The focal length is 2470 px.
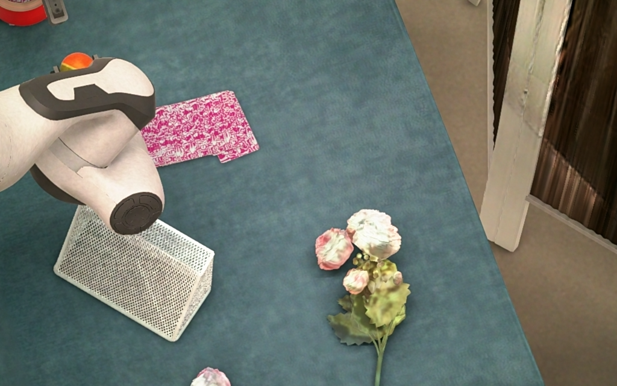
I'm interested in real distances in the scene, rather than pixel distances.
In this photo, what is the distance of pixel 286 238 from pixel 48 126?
658mm

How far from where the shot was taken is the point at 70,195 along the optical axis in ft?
9.86

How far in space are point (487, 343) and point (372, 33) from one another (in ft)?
1.61

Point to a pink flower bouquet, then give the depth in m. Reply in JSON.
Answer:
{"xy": [382, 291], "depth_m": 3.298}

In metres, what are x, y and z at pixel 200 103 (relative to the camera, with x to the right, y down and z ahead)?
(-0.151, -0.126, 3.468)

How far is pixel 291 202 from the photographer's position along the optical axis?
11.203 feet

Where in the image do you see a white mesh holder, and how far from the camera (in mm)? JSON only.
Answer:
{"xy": [82, 213], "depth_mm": 3281}

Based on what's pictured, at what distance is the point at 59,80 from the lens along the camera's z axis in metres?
2.86

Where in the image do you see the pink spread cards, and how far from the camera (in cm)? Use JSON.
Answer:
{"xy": [181, 114], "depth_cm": 346.0}

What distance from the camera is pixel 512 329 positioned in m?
3.35

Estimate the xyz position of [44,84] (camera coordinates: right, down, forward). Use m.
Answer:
(-0.302, -0.124, 2.829)

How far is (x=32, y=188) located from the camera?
11.201ft

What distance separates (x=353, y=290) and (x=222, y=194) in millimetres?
252

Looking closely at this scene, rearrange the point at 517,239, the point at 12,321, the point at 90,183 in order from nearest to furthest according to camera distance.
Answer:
the point at 90,183, the point at 12,321, the point at 517,239

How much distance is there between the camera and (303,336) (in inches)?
131.35

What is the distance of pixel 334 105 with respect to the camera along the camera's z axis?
347.6 cm

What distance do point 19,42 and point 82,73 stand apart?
2.033 feet

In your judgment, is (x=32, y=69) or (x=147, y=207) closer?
(x=147, y=207)

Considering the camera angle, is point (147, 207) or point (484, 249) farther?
point (484, 249)

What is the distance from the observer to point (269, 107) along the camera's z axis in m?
3.47
